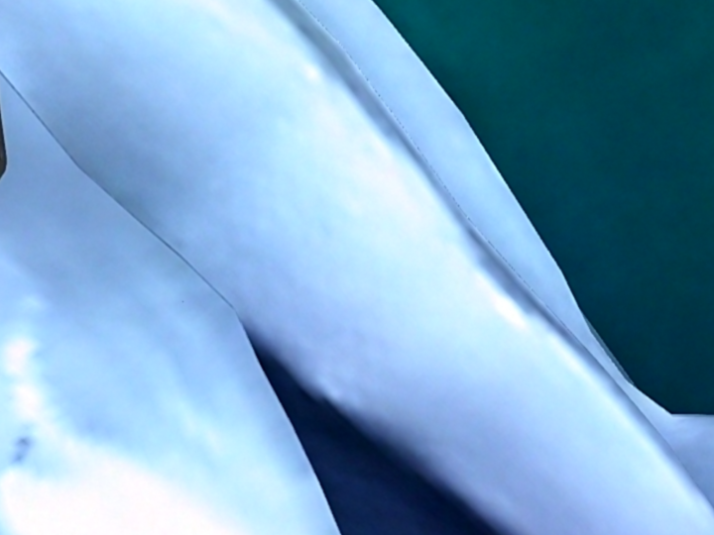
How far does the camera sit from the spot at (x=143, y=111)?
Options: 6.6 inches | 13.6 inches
6.6 inches
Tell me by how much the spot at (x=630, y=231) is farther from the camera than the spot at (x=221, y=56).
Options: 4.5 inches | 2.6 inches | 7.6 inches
4.5 inches
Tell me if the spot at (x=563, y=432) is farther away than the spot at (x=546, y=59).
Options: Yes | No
No
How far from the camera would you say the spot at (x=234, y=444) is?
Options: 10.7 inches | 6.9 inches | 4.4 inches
6.9 inches
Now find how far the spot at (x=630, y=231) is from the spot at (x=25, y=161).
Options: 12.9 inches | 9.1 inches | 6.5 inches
6.5 inches
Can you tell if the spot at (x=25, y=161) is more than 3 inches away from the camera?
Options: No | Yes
Yes
